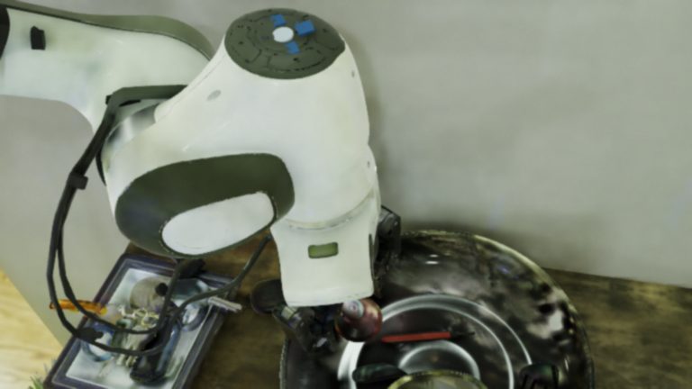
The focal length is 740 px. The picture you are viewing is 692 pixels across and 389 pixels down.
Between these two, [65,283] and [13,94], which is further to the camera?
[65,283]

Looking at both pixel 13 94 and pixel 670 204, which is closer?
pixel 13 94

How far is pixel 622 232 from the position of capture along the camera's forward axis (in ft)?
2.294

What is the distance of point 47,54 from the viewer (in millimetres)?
473

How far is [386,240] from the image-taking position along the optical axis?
0.678m

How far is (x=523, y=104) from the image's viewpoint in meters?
0.609

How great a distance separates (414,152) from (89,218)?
1.489 ft

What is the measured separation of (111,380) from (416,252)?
32.6cm

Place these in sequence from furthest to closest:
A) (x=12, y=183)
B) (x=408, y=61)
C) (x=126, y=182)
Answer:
(x=12, y=183) > (x=408, y=61) > (x=126, y=182)

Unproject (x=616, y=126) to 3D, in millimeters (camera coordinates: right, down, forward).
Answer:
(220, -55, 603)

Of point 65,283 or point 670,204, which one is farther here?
point 670,204

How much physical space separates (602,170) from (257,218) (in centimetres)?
33.4

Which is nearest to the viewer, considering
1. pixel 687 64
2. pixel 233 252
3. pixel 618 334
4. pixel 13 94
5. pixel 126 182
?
pixel 126 182

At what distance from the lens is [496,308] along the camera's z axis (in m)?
0.721

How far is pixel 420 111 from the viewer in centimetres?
64.3

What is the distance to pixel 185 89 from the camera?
448 millimetres

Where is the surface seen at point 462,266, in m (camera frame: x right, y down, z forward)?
(0.117, 0.073, 0.742)

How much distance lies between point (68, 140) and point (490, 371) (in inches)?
19.79

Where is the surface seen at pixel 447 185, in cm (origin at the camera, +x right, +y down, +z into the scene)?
(9.7, -0.9, 70.8)

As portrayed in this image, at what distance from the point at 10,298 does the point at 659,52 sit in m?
1.617

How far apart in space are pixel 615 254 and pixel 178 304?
0.433 metres

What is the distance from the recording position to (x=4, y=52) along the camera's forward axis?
1.494 ft

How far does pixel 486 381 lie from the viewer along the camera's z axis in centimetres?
68.0
